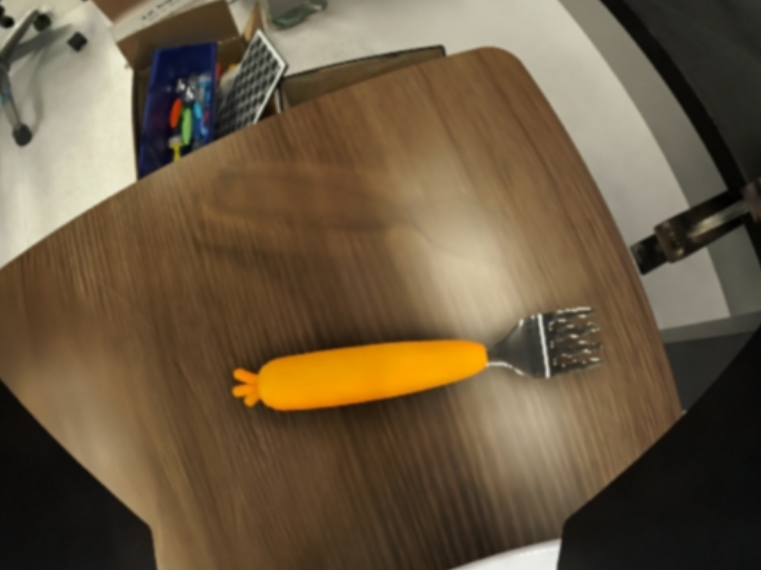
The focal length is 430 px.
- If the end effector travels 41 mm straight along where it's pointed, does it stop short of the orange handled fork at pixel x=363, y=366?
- yes
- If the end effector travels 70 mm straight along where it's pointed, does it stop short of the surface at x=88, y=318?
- yes
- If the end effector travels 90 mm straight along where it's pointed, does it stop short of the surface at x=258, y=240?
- yes
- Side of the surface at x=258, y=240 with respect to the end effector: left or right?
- left
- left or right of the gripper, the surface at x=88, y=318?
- left
